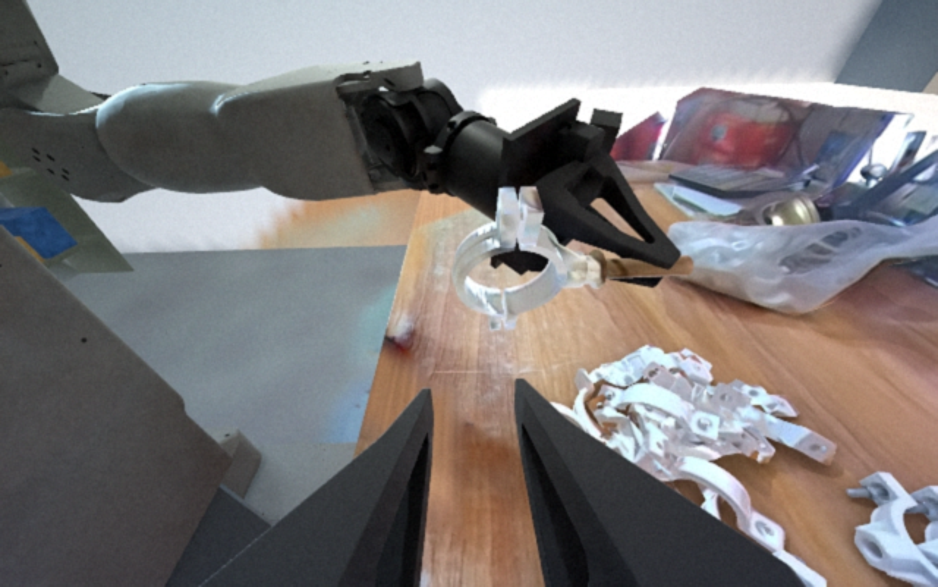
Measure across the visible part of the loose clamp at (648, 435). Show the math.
Real size ≈ 4.8 cm
Endpoints: (627, 412), (669, 459)
Size in pixels = sqrt((669 - 627)^2 + (459 - 412)^2) = 63 px
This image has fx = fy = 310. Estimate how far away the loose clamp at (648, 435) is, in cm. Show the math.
Depth = focal length * real size / size in pixels = 310 * 4.8 / 63 = 23.6 cm
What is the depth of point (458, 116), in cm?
21.6
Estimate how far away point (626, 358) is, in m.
0.303
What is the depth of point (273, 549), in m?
0.045
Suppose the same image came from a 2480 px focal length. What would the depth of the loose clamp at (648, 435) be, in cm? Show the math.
Depth = focal length * real size / size in pixels = 2480 * 4.8 / 63 = 189.0 cm
